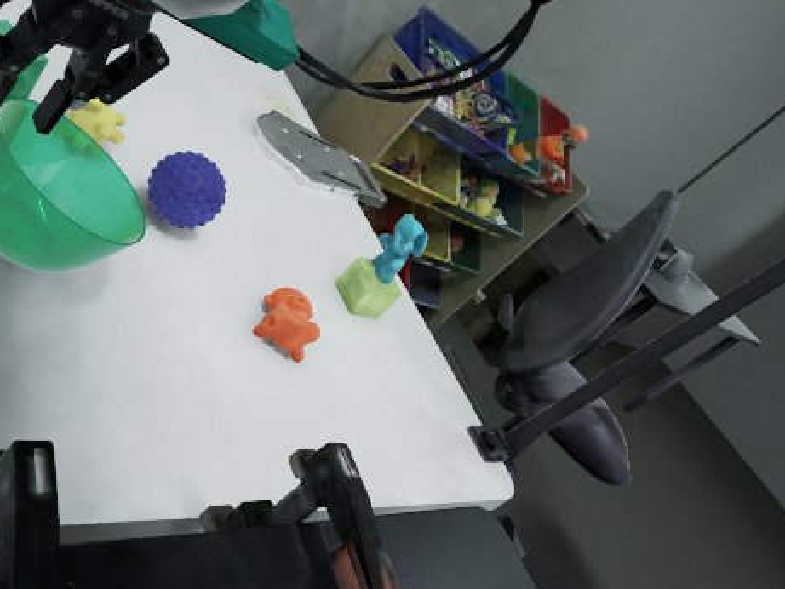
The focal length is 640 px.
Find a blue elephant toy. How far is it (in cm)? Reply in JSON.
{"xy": [394, 254], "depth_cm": 80.9}
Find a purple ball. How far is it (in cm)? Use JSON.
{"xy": [181, 186], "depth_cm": 65.8}
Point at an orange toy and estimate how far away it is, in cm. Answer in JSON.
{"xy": [297, 315], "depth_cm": 65.9}
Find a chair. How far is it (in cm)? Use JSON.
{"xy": [637, 244], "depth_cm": 162.5}
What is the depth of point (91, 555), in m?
0.291
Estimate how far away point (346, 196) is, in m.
1.085
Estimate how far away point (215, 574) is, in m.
0.324
